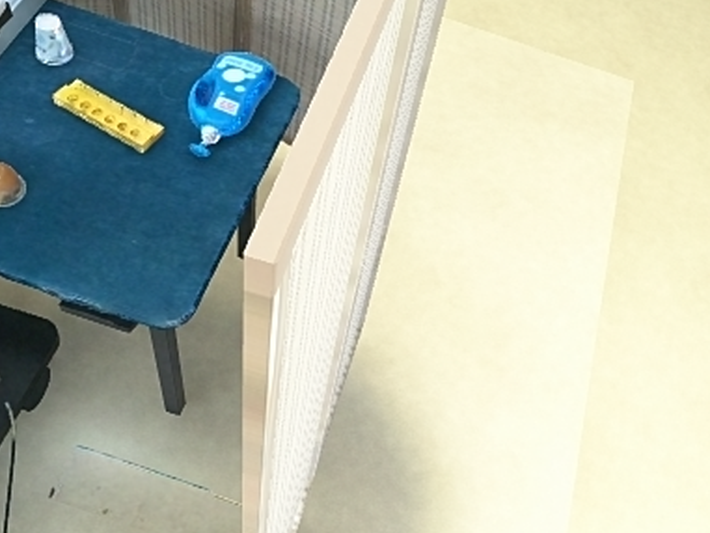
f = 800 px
Q1. Is the blue pump bottle at x=220, y=116 in excess of 2 ft from the lens?
A1. yes

Q2. How far from the blue pump bottle at x=220, y=116 is the yellow block at x=75, y=101?
A2. ~1.0 ft

Q3. If I'm looking through this camera, how far away is the yellow block at x=75, y=101?
A3. ~5.7 ft

